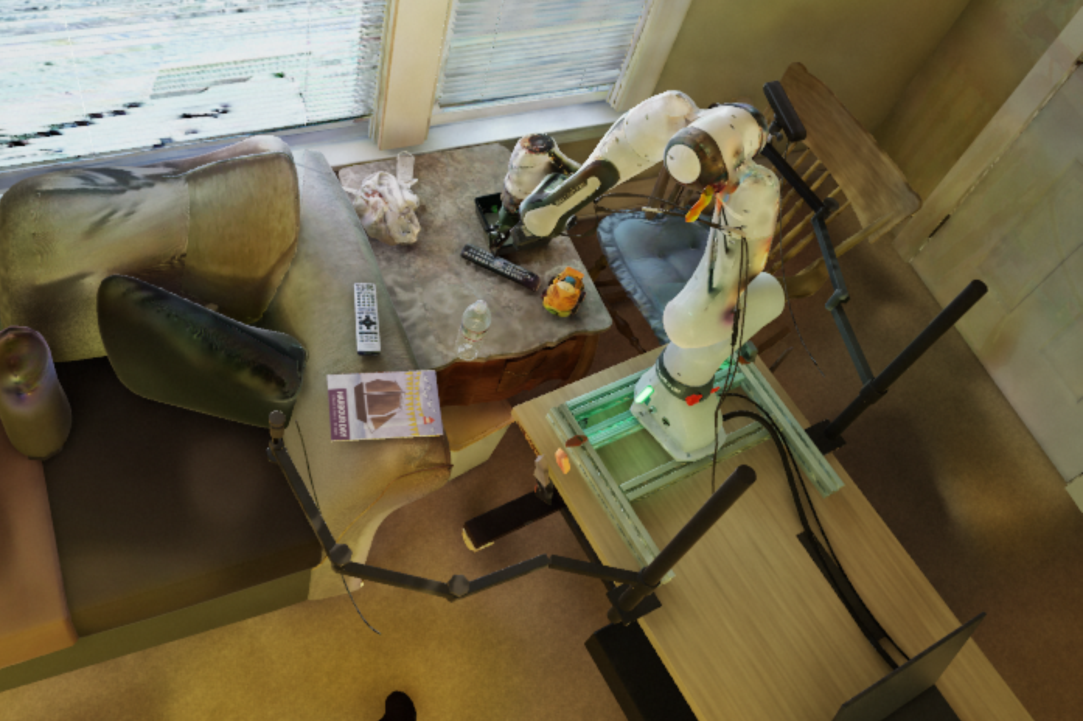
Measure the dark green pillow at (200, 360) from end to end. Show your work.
Physical size ≈ 43.6 cm
Endpoints: (98, 322), (297, 396)
Size in the image = √((297 − 98)² + (396 − 322)²) = 212 px
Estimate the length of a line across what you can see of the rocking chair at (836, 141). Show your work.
Physical size ≈ 50.7 cm
Endpoints: (797, 62), (882, 235)
Size in the image = √((882 − 797)² + (235 − 62)²) = 193 px
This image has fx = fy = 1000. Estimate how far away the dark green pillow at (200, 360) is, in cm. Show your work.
Depth = focal length × physical size / size in the image = 1000 × 43.6 / 212 = 205.7 cm
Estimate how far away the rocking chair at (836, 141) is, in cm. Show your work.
Depth = focal length × physical size / size in the image = 1000 × 50.7 / 193 = 262.7 cm
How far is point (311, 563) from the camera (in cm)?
226.5
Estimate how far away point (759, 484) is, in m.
2.15
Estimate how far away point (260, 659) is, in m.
2.46
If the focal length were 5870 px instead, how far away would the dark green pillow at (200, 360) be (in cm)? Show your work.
Depth = focal length × physical size / size in the image = 5870 × 43.6 / 212 = 1207.2 cm
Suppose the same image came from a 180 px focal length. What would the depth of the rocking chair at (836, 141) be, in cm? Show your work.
Depth = focal length × physical size / size in the image = 180 × 50.7 / 193 = 47.3 cm
